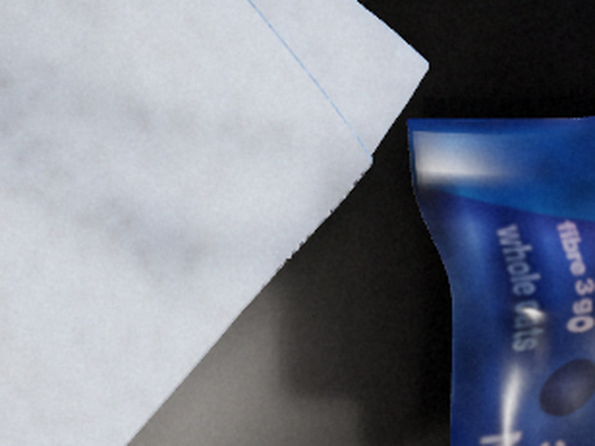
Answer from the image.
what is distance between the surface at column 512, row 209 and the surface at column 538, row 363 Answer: The distance of the surface at column 512, row 209 from the surface at column 538, row 363 is about 1.0in.
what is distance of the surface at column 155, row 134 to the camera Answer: The camera is separated from the surface at column 155, row 134 by 7.8in.
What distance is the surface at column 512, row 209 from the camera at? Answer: The camera is separated from the surface at column 512, row 209 by 7.4in.
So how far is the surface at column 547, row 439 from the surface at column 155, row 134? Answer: Going straight from the surface at column 547, row 439 to the surface at column 155, row 134 covers 3.2in.
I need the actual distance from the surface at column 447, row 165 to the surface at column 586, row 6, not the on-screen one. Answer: The 3D distance between the surface at column 447, row 165 and the surface at column 586, row 6 comes to 1.4in.
